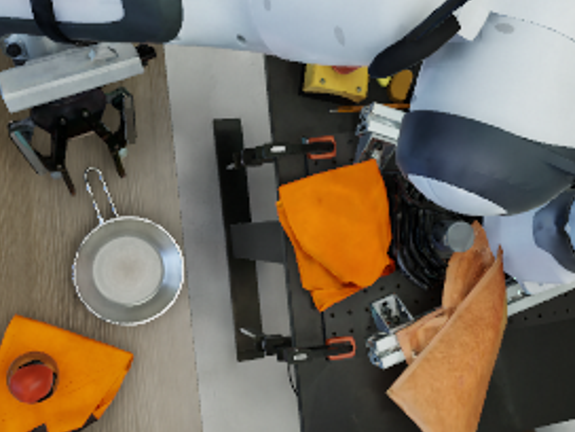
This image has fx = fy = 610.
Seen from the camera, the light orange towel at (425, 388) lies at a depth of 78.4 centimetres.
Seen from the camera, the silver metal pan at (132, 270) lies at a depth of 78.5 centimetres.
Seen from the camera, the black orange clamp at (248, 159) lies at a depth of 84.3 centimetres.
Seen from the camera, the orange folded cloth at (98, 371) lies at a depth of 75.8 centimetres.
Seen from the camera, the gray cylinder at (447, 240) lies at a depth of 78.2 centimetres.
